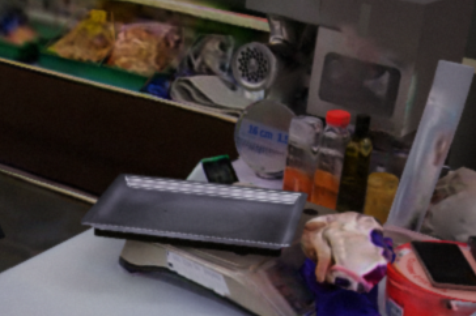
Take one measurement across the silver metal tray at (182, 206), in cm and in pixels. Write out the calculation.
Real size ≈ 34.4 cm
Edges: (96, 202), (298, 225)
Apparent size = √((298 - 96)² + (225 - 202)²) = 203 px
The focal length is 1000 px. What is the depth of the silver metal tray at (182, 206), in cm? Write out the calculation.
Depth = focal length · real size / apparent size = 1000 · 34.4 / 203 = 169.5 cm
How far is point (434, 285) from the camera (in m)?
1.545
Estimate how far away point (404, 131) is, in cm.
193.0
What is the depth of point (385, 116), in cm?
193.4
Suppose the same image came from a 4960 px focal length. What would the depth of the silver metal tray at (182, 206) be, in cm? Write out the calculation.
Depth = focal length · real size / apparent size = 4960 · 34.4 / 203 = 840.5 cm
